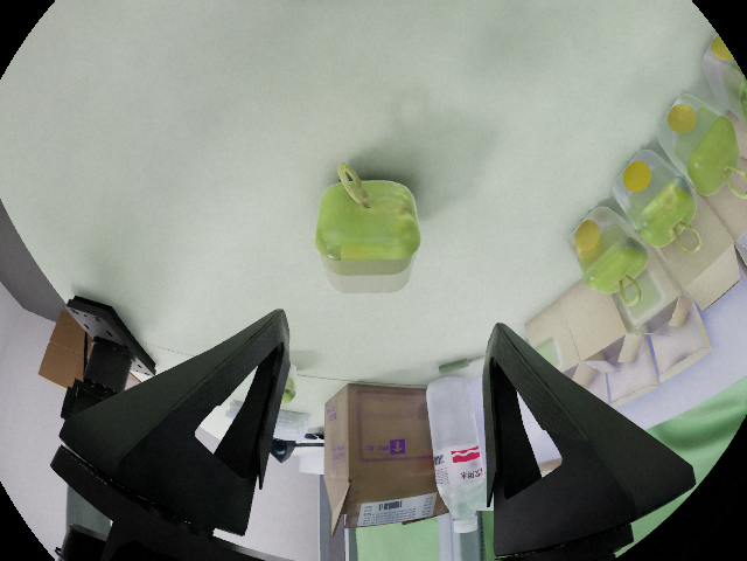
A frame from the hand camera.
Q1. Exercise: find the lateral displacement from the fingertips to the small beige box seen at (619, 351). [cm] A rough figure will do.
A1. Estimate: 22 cm right.

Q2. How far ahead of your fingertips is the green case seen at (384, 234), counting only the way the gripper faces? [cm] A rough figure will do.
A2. Roughly 3 cm.

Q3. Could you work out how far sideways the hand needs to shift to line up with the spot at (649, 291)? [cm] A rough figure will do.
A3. Maybe 19 cm right.

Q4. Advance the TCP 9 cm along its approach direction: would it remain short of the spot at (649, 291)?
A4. no

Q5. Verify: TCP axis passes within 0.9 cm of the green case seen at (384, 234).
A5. no

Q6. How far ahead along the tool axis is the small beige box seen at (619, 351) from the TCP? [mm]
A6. Roughly 68 mm.

